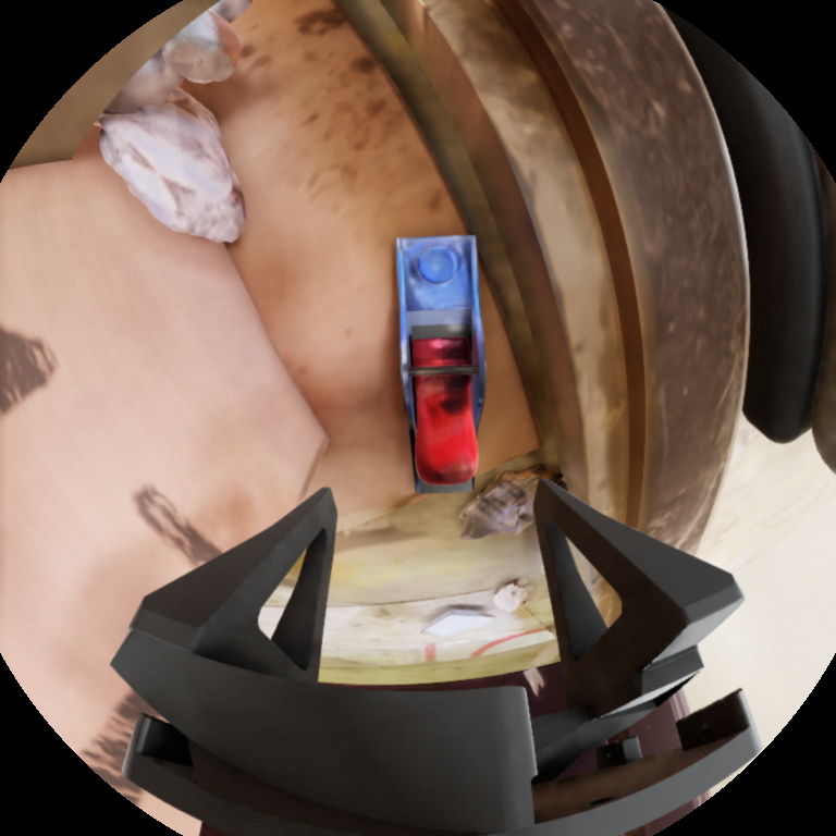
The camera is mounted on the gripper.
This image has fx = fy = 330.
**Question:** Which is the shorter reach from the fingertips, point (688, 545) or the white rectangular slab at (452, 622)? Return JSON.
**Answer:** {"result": "point (688, 545)"}

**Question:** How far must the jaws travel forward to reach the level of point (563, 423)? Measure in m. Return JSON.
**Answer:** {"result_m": 0.090}

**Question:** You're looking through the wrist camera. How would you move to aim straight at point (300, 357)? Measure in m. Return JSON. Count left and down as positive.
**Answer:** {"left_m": 0.082, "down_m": -0.016}

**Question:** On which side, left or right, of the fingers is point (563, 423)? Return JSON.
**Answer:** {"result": "right"}

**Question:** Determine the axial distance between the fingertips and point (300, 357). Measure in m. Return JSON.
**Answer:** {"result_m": 0.107}

